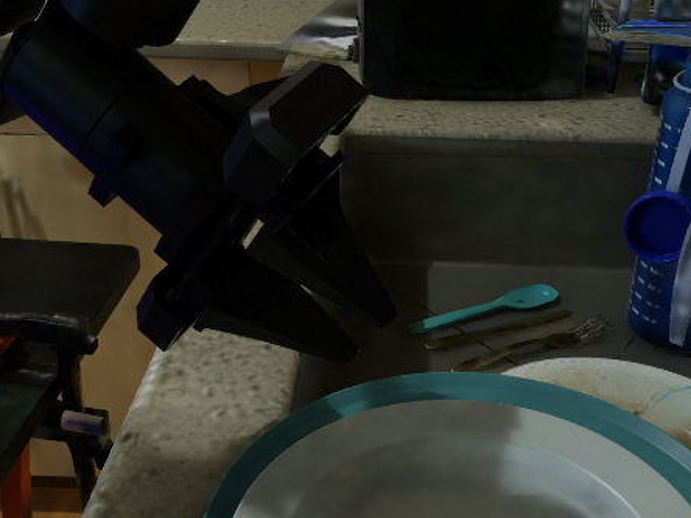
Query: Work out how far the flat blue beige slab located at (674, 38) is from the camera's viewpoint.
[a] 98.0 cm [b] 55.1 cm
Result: [a]
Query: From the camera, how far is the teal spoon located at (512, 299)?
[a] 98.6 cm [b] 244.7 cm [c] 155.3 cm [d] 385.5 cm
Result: [a]
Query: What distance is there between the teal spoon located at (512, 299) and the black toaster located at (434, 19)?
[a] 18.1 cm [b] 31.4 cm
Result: [b]
